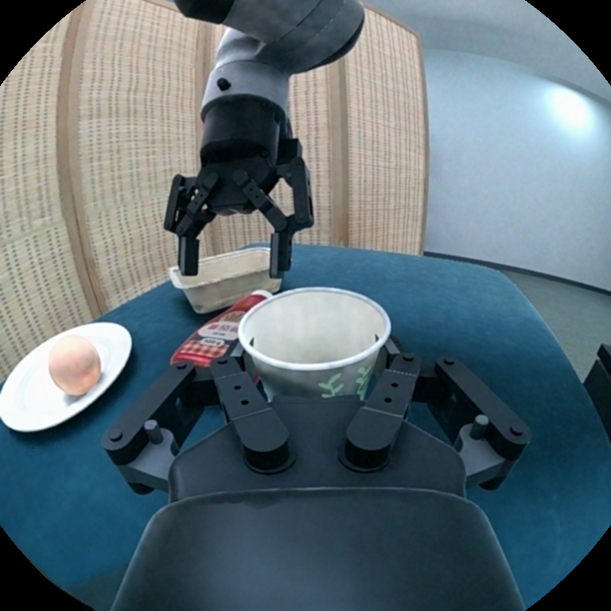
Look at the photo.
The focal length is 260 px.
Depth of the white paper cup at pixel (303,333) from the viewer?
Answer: 0.169 m
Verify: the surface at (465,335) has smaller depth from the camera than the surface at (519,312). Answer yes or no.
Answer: yes
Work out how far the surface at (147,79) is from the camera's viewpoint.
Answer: 0.474 m
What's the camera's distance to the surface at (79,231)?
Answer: 0.466 m
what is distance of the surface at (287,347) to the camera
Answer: 0.168 m
